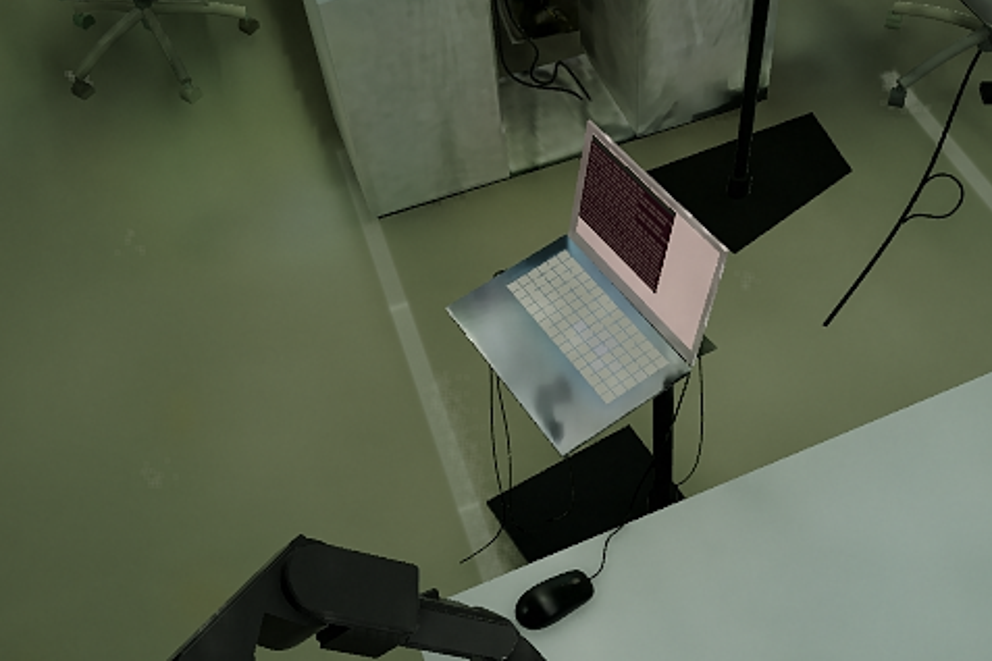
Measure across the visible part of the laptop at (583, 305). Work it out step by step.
Actual size ≈ 37.5 cm
Endpoints: (507, 386), (679, 203)
Size in pixels = √((679 − 507)² + (386 − 203)²) = 251 px
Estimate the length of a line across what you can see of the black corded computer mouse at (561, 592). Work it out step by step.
Actual size ≈ 11.8 cm
Endpoints: (518, 622), (587, 575)
Size in pixels = √((587 − 518)² + (622 − 575)²) = 83 px
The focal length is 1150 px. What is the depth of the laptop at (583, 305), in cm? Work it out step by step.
Distance = focal length × actual size / size in pixels = 1150 × 37.5 / 251 = 171.8 cm
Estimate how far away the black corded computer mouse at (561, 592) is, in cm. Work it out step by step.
Distance = focal length × actual size / size in pixels = 1150 × 11.8 / 83 = 163.5 cm
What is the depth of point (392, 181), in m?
3.053
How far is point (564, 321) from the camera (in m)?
1.743
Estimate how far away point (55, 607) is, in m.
2.478
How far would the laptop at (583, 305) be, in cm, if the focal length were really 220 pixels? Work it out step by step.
Distance = focal length × actual size / size in pixels = 220 × 37.5 / 251 = 32.9 cm
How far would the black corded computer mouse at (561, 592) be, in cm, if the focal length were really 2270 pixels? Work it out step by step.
Distance = focal length × actual size / size in pixels = 2270 × 11.8 / 83 = 322.7 cm
